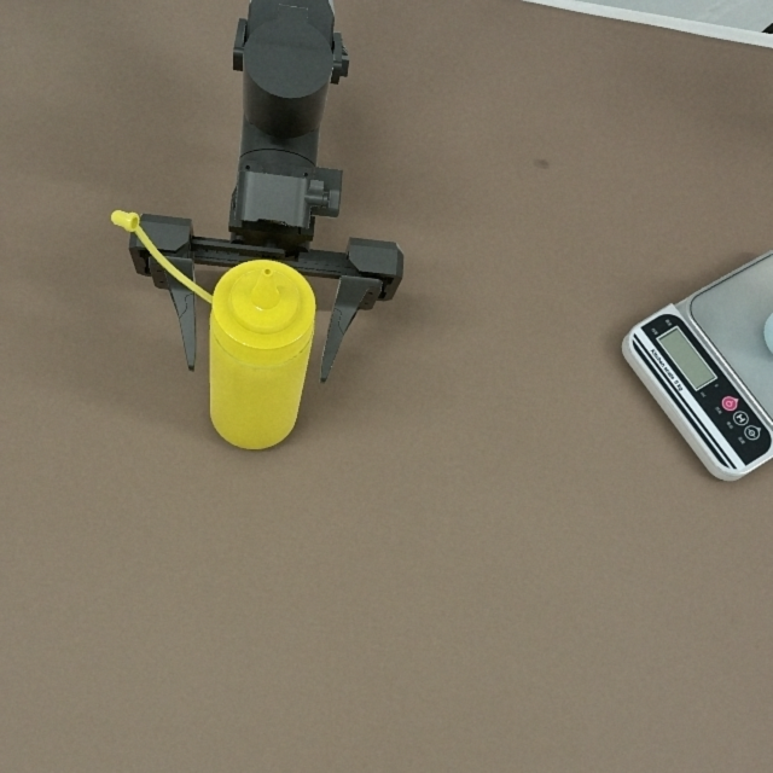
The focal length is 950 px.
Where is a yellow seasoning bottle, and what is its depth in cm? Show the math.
Position in the image: (248, 394)
Edge pixels: (210, 376), (301, 389)
Size in pixels = √((301 − 210)² + (389 − 376)²) = 92 px
Actual size ≈ 6.2 cm
Distance = focal length × actual size ÷ size in pixels = 950 × 6.2 ÷ 92 = 64.0 cm
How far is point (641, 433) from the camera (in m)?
0.773
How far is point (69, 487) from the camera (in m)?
0.676
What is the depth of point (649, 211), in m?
0.872
